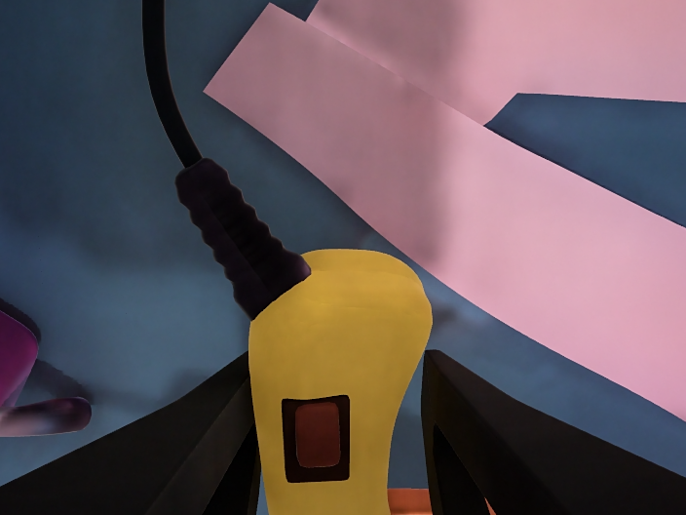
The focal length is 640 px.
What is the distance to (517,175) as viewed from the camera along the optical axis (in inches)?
5.71

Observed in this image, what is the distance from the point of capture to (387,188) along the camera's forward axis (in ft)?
0.487

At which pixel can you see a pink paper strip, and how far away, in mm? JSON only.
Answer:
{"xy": [633, 324], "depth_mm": 159}

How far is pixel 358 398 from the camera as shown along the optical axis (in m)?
0.096

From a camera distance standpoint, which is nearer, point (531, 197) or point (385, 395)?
point (385, 395)

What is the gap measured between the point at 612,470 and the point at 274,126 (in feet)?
0.345

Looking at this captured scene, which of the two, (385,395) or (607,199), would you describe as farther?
(607,199)

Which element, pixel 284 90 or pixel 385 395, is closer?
pixel 385 395

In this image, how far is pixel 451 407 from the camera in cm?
9.5

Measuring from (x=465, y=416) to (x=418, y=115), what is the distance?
0.249 ft

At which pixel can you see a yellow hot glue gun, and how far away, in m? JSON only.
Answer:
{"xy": [325, 371], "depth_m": 0.093}

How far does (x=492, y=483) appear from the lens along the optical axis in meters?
0.075

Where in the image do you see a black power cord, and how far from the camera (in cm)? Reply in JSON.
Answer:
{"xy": [162, 96], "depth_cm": 8.9}

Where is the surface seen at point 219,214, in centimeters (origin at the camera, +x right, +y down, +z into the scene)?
(-1.8, -0.6, 9.1)

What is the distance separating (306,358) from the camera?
0.092 metres

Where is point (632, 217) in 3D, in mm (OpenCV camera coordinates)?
(67, -9, 147)

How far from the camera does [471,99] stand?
0.457ft

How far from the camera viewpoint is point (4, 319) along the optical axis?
173mm

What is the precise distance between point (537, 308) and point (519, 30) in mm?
66

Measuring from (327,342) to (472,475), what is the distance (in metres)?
0.026
